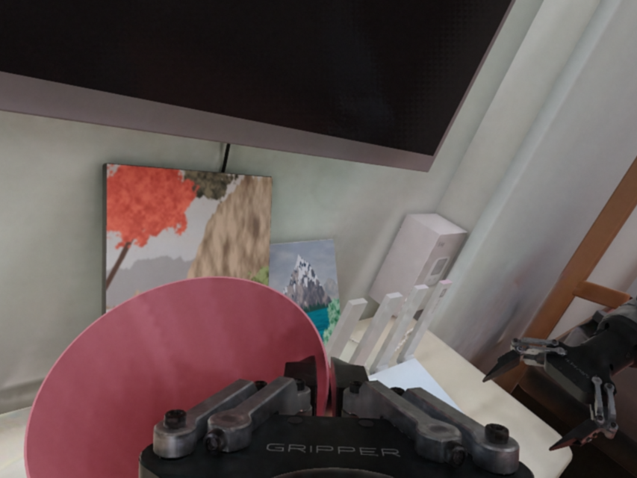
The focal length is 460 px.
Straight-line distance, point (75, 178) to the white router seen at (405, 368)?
48.7 centimeters
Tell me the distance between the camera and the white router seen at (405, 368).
66.1 centimeters
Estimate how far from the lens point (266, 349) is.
27.6 centimeters
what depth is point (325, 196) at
65.2 centimeters
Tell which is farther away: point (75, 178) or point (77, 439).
point (75, 178)
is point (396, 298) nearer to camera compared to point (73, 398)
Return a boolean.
false
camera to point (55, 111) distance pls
26.8 centimeters
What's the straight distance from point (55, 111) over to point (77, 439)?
18.3 centimeters
